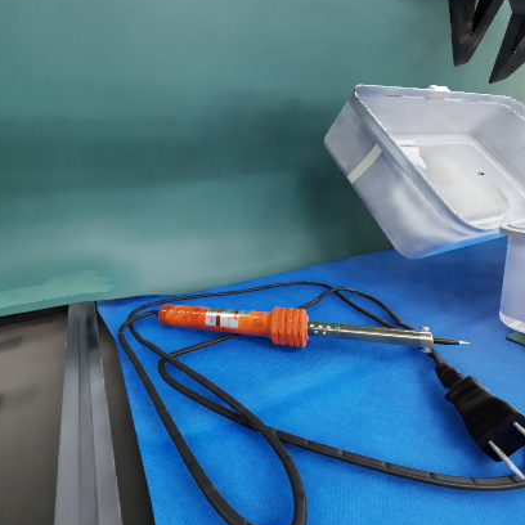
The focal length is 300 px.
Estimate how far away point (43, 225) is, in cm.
27.9
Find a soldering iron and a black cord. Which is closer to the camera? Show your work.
Soldering iron: pixel (297, 331), depth: about 20.1 cm
Black cord: pixel (479, 409), depth: about 13.5 cm
Comparison: 13.5 < 20.1
Closer: black cord
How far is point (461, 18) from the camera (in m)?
0.26
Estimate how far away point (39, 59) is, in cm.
26.8
